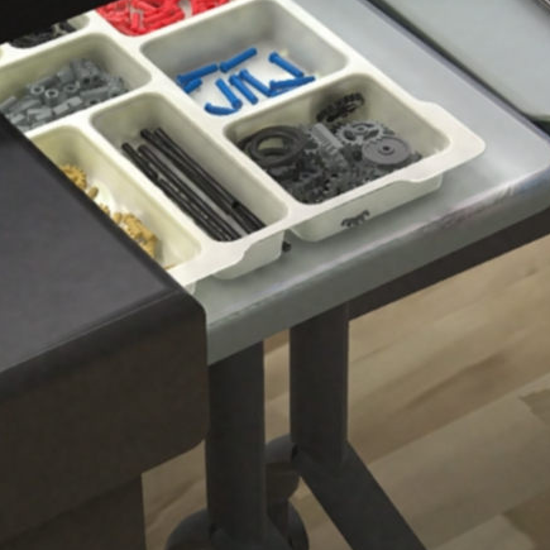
As the crow flies, the black axles at (191, 165) to the point at (519, 434) is 83 cm.
Measured from the camera, the point at (195, 167) is 119 cm away.
The grey pulley at (397, 148) lies at roughly 119 cm from the camera.
The black axles at (191, 165) have a depth from the camera of 119 cm.
From where the picture was taken, the point at (403, 137) is about 121 cm away.
The picture puts the point at (544, 467) at a depth of 193 cm.
The point at (519, 434) is at a depth of 196 cm.
